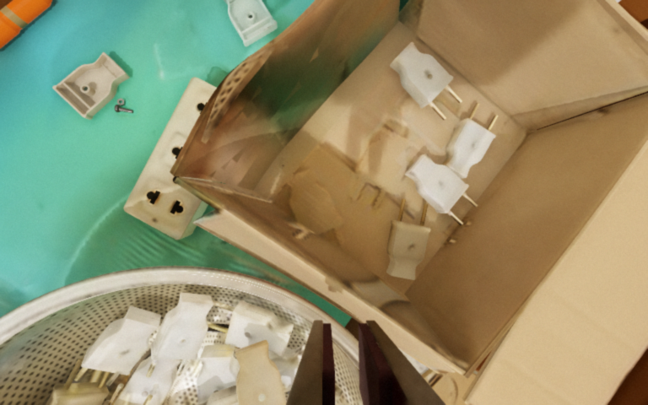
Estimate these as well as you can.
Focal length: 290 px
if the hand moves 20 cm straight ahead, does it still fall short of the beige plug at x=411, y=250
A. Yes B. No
B.

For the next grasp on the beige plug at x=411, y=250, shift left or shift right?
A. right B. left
A.

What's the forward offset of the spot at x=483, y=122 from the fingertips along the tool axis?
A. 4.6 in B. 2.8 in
A.

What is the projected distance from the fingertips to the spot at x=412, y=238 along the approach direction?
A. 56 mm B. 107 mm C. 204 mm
B.

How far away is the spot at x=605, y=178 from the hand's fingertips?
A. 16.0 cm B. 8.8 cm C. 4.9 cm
A.

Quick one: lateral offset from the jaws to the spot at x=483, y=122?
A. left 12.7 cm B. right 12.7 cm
B.

